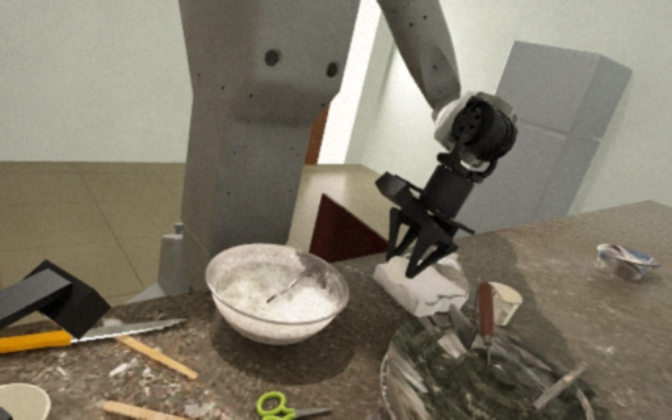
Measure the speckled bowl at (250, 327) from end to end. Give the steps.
Real size ≈ 17.2 cm
Opposite edges: (212, 294), (348, 294)
Size in pixels = 348 − 212 = 136 px
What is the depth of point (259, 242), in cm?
86.7
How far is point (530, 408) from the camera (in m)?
0.408
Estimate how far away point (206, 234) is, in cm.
79.9
